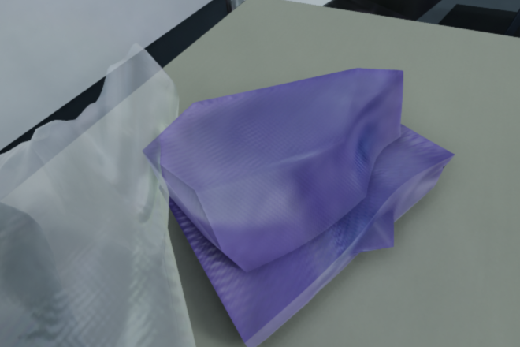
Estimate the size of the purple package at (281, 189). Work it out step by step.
Real span ≈ 12.4 cm
Endpoints: (190, 246), (400, 115)
Span in the image = √((400 - 190)² + (246 - 115)²) = 248 px
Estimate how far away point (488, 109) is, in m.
0.198
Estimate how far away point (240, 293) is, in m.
0.104
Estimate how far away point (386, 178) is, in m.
0.131
